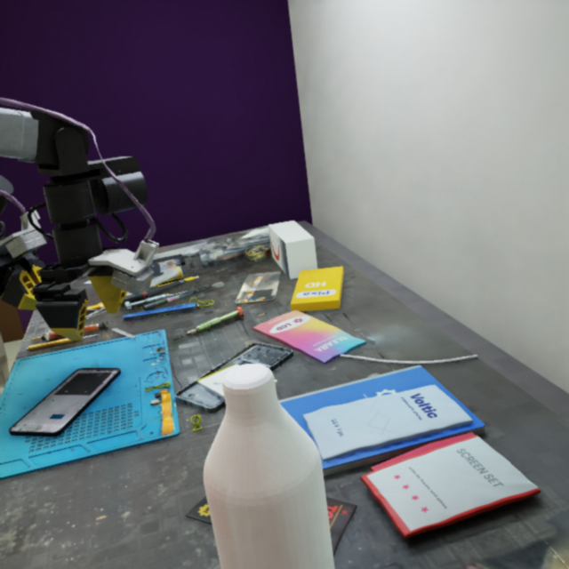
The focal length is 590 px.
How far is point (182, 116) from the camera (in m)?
1.474
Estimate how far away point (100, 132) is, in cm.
143.6
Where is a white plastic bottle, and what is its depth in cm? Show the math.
Pixel: (269, 489)
Endpoints: (207, 499), (324, 484)
Size in pixels = √((324 - 207)² + (499 - 484)²) = 118 px
True size ≈ 7.3 cm
Depth = focal length · true size / size in pixels = 590 · 7.3 / 118 = 36.5 cm
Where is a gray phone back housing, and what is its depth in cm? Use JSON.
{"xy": [274, 360], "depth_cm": 83.9}
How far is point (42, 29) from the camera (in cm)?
134.1
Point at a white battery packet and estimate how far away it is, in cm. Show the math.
Pixel: (365, 430)
Endpoints: (313, 437), (454, 400)
Size in pixels = √((454 - 313)² + (437 - 400)²) = 146 px
True size ≈ 16.5 cm
Depth = focal length · true size / size in pixels = 590 · 16.5 / 146 = 66.7 cm
